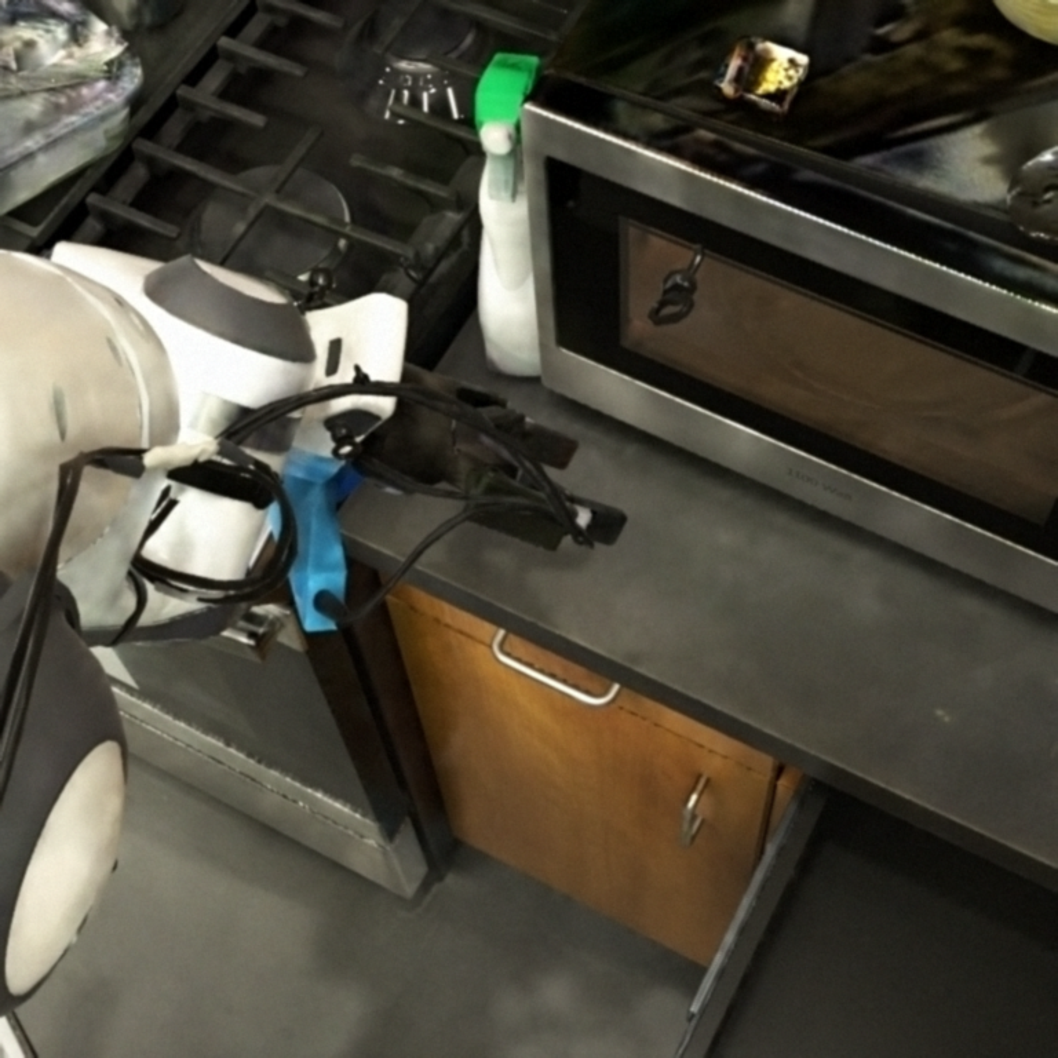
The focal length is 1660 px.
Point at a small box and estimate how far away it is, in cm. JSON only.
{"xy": [754, 86], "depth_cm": 93.4}
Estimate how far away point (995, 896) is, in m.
1.181
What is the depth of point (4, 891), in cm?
38.7
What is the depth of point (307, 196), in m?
1.255
